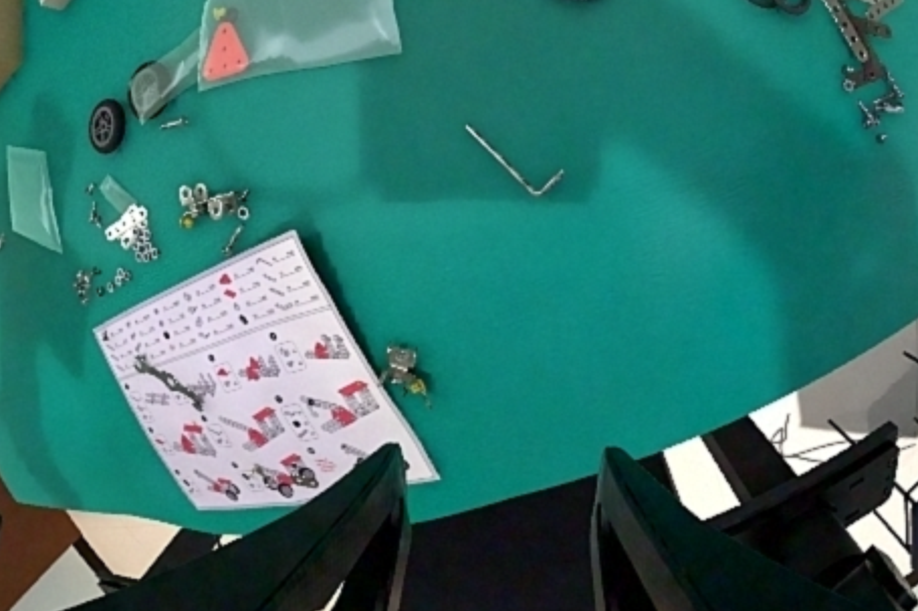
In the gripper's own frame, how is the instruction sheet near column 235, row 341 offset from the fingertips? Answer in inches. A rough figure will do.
6 inches left, 2 inches down, 5 inches forward
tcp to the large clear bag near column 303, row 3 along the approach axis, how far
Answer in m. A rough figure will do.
0.15 meters
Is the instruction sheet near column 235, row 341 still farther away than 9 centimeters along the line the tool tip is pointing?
Yes
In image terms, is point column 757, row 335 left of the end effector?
No
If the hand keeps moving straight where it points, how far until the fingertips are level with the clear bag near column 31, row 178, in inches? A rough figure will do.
6 inches
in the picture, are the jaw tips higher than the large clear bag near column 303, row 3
No
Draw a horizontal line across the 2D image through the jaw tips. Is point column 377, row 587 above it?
No
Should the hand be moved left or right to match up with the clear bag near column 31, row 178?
Left
